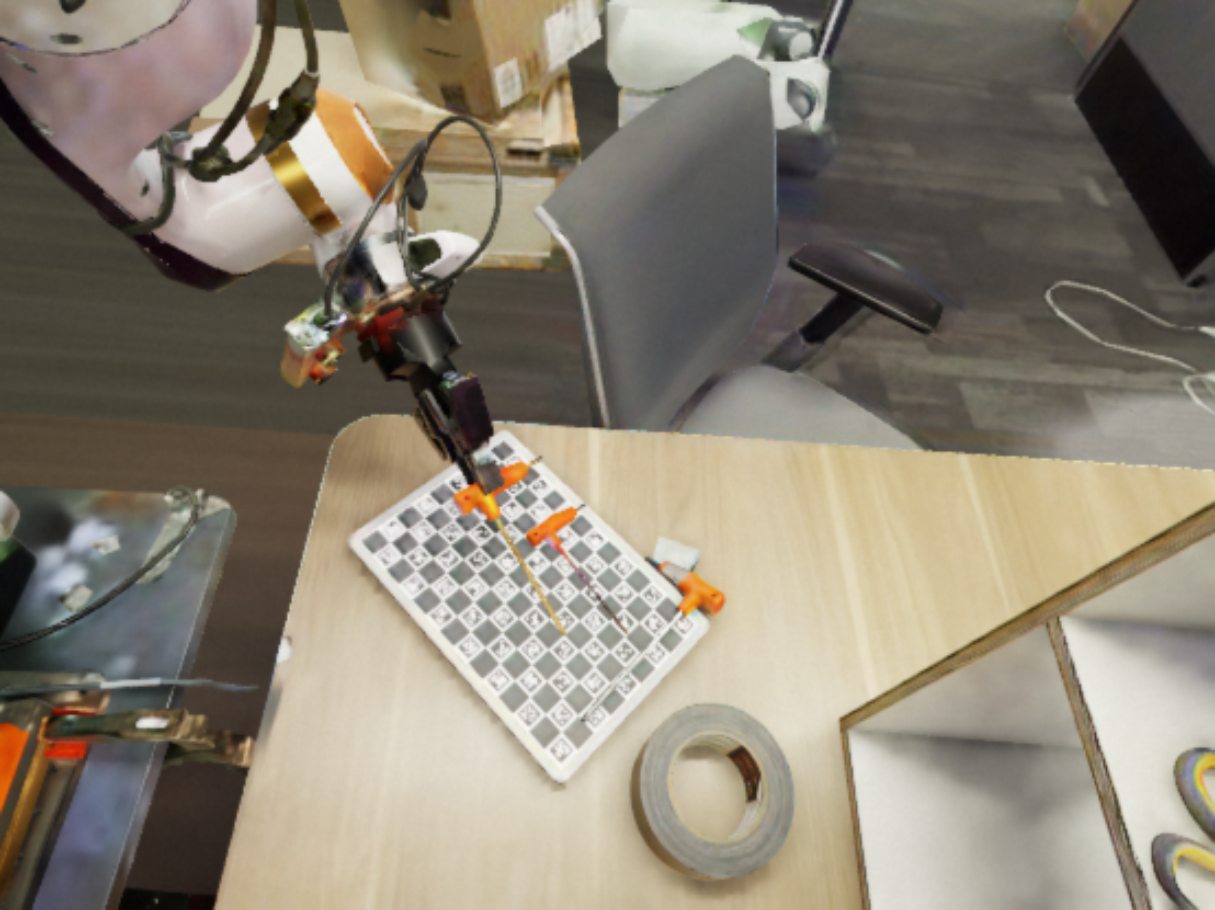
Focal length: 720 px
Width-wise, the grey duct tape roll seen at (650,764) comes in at 5.3 in.
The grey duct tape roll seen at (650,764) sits 22.7 in from the camera.
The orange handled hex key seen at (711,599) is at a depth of 26.6 in.
